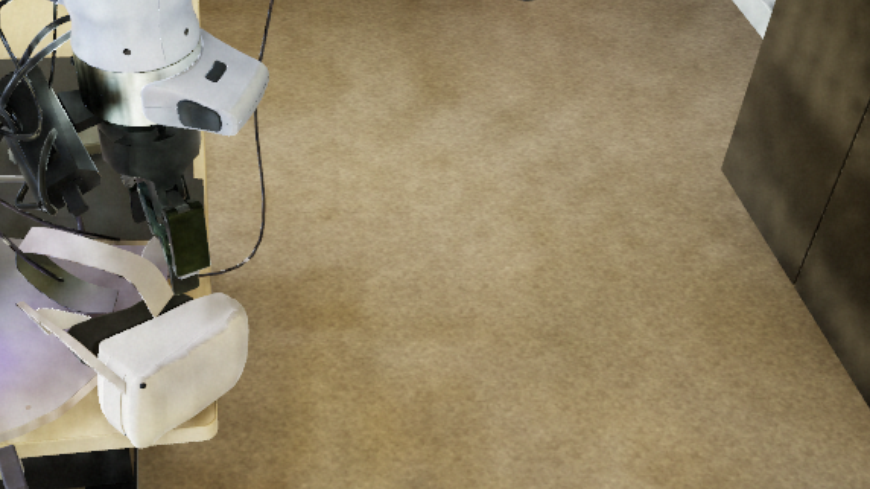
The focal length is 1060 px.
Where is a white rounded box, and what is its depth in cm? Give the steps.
Pixel: (196, 341)
Edges: (72, 233), (208, 405)
Size in pixels = √((208 − 72)² + (405 − 233)²) = 219 px
Actual size ≈ 20.9 cm
Depth = focal length × actual size / size in pixels = 1060 × 20.9 / 219 = 101.2 cm
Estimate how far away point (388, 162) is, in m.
2.552
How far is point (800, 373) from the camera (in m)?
2.095
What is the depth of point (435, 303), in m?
2.189
